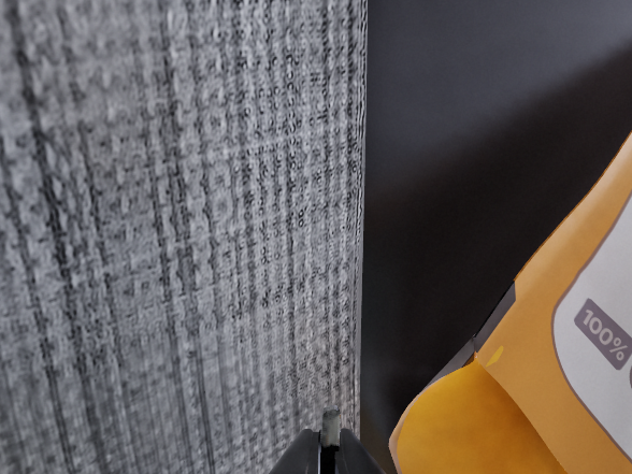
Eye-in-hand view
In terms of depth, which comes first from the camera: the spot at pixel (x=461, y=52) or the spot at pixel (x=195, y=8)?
The spot at pixel (x=195, y=8).
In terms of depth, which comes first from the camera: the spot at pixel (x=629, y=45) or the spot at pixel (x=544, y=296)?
The spot at pixel (x=544, y=296).
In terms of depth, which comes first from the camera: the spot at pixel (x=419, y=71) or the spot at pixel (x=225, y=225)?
The spot at pixel (x=225, y=225).
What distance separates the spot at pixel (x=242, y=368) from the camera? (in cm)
Approx. 11.4 cm.
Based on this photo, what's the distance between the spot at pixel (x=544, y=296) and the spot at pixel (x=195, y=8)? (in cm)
Approx. 9.0 cm.
